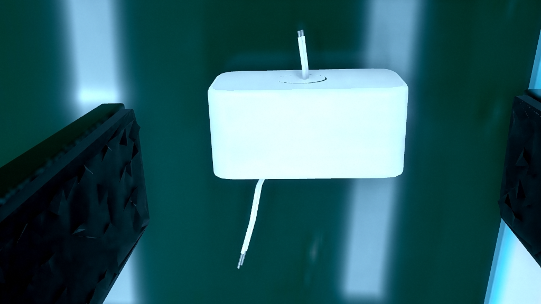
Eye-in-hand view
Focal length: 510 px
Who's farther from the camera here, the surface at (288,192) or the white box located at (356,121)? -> surface at (288,192)
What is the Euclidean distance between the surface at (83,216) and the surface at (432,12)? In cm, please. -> 8.2
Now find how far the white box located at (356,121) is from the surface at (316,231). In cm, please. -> 4.2
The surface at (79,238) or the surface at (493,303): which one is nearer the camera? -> surface at (79,238)
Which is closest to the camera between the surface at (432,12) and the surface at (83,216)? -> surface at (83,216)
